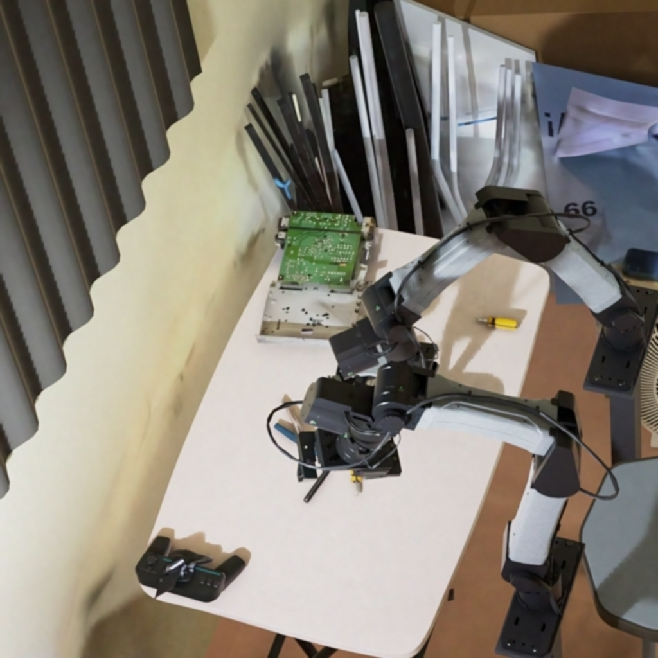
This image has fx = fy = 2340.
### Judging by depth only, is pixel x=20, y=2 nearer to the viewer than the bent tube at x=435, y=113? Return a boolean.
true

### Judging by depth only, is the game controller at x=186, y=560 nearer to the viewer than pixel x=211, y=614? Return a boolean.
true

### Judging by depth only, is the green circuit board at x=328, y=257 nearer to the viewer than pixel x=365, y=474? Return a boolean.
false

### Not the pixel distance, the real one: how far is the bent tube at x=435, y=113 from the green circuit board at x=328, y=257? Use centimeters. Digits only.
41

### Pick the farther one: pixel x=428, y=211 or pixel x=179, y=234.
pixel x=428, y=211

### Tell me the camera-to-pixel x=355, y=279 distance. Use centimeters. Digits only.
384

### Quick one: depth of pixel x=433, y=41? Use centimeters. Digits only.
400

